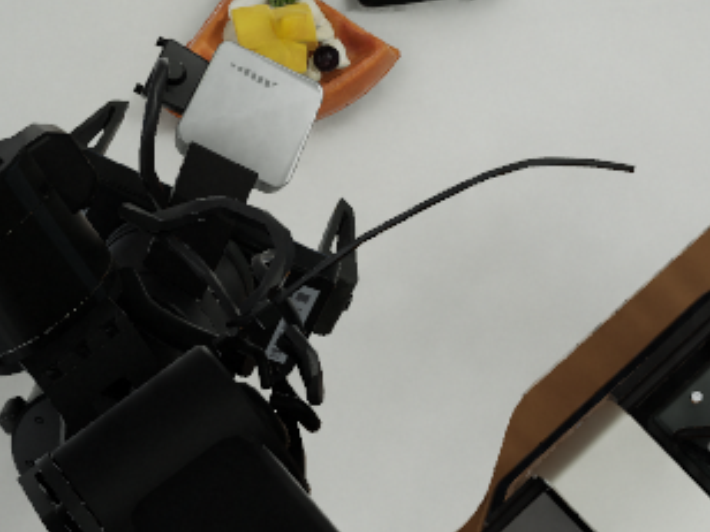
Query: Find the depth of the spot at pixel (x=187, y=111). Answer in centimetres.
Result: 70.8
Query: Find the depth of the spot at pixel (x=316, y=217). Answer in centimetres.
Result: 95.8
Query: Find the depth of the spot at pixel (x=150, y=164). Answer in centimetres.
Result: 69.3
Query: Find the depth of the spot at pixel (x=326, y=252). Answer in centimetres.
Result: 80.6
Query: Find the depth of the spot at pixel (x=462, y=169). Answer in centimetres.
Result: 96.4
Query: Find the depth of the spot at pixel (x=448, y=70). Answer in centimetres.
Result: 97.5
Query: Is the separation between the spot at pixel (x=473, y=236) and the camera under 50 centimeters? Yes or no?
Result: no
